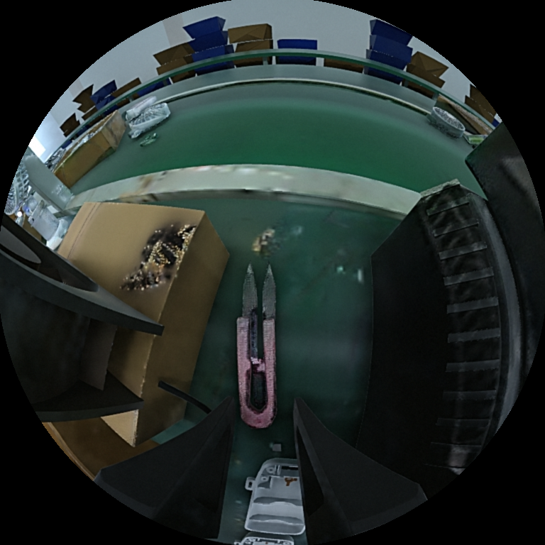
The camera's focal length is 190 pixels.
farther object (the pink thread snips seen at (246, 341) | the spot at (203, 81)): The spot at (203, 81).
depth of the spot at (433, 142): 18.8 cm.
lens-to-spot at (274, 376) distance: 9.4 cm.
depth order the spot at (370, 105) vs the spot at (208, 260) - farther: The spot at (370, 105).
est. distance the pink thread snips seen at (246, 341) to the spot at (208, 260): 4.9 cm.
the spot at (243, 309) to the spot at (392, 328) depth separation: 3.2 cm.
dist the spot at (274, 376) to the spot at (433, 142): 41.0 cm.
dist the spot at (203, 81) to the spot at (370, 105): 55.4 cm.
